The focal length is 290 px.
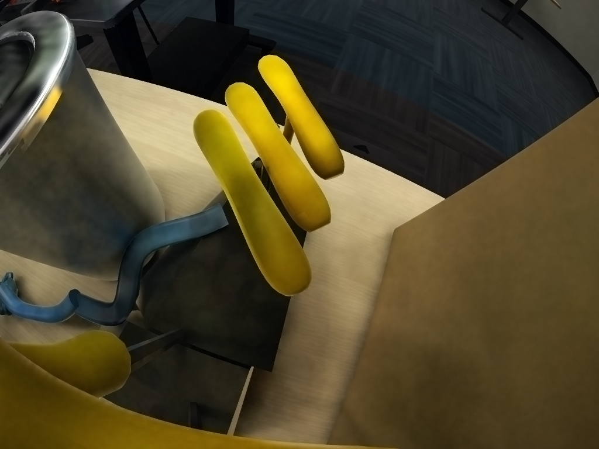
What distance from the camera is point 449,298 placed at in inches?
4.85

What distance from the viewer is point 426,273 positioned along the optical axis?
0.505ft

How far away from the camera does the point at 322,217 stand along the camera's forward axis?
0.316ft

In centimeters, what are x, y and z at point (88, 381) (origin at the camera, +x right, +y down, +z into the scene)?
(-3.5, 2.6, 3.4)

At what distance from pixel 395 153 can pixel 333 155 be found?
51.93 inches

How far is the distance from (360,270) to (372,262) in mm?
13

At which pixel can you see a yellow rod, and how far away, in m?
(301, 187), 0.095 m

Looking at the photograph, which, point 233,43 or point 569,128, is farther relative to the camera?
point 233,43

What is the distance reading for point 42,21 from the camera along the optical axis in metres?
0.062

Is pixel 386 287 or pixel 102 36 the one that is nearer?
pixel 386 287

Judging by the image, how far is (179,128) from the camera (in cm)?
22.9

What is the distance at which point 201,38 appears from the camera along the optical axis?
108.4cm

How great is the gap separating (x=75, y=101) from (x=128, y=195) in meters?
0.067

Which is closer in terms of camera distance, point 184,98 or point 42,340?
point 42,340

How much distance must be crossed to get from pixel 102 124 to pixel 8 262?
0.688 feet

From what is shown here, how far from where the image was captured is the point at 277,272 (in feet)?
0.261

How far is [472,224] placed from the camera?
126 mm

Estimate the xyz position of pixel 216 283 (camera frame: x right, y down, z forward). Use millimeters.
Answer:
(-46, 33, 154)
